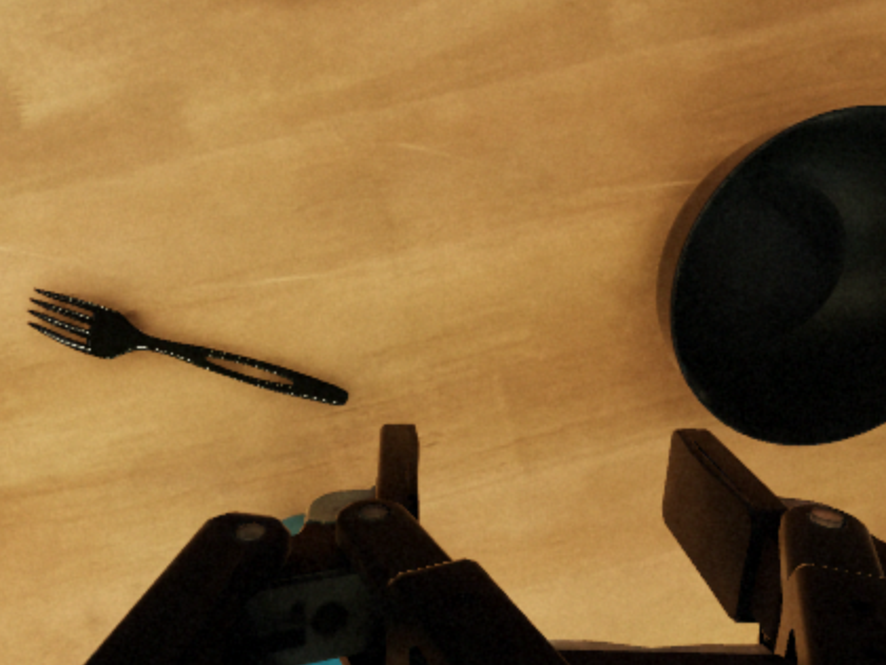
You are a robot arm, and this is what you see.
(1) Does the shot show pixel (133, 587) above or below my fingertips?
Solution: In the shot, pixel (133, 587) is below the fingertips.
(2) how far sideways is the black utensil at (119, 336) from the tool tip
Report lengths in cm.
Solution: 17.4 cm to the left, roughly.
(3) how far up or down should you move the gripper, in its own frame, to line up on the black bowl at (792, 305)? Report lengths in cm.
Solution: Move the gripper 3.7 cm down.
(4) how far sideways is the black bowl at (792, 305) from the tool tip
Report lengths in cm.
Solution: 20.2 cm to the right, roughly.
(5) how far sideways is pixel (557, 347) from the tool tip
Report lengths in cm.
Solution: 6.6 cm to the right, roughly.
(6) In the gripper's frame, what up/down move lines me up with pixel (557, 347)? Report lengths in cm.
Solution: For the arm to point straight at pixel (557, 347), its up/down shift in gripper coordinates is 6.0 cm down.
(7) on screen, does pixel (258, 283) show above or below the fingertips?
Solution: In the camera image, pixel (258, 283) is above the fingertips.
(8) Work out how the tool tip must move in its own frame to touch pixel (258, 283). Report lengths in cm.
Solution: Measured from the fingertips in the gripper's frame, pixel (258, 283) lies 10.3 cm to the left, 1.8 cm down and 25.7 cm forward.
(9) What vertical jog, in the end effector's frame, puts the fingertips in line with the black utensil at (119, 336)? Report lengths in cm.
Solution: Go 4.2 cm down.
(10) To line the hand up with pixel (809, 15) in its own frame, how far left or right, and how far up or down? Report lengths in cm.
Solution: Shift 18.4 cm to the right and 11.7 cm up.
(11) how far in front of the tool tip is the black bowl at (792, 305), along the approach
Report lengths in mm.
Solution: I'd say 292 mm.
